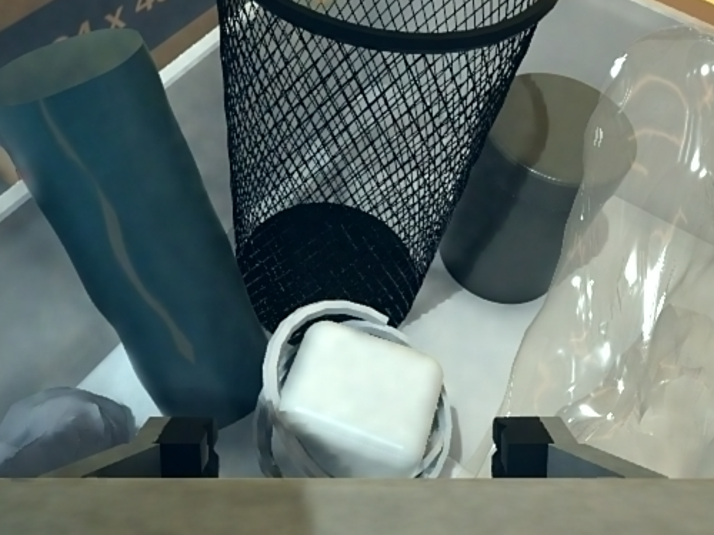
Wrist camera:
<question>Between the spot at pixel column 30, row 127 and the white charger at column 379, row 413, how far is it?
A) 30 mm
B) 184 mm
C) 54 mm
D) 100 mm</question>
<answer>D)</answer>
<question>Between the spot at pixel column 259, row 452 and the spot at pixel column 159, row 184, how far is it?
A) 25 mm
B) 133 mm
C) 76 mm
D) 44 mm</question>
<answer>C)</answer>
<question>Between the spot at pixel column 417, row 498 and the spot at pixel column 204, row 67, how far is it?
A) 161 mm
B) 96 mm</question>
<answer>A)</answer>
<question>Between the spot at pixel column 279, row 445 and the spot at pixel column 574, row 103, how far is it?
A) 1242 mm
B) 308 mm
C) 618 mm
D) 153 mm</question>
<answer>D)</answer>
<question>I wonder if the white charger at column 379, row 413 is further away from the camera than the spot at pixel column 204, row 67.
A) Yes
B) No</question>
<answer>B)</answer>
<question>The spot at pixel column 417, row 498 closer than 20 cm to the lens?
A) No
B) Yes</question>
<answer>B)</answer>
